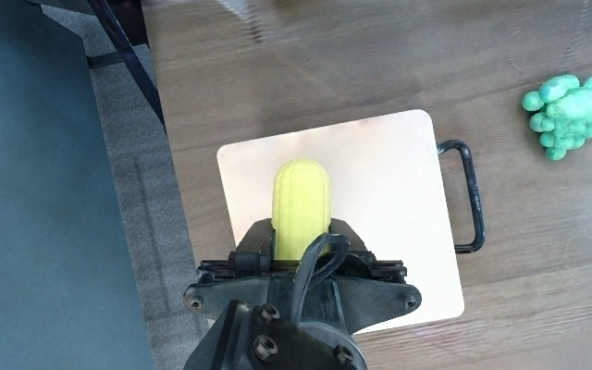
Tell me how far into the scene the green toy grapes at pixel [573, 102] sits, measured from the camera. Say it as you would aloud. Three hundred fifteen millimetres.
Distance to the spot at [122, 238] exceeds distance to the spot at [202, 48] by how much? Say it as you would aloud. Six hundred seventy-six millimetres.
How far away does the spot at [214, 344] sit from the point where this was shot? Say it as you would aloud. Eighty-seven millimetres.
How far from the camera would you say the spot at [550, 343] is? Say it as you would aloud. Three hundred sixty-one millimetres.
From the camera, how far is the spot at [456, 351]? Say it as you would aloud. Three hundred sixty-four millimetres.
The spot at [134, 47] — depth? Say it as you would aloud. One thousand eighty-three millimetres.
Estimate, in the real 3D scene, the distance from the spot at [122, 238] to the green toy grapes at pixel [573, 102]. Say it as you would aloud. One thousand fifty-eight millimetres.
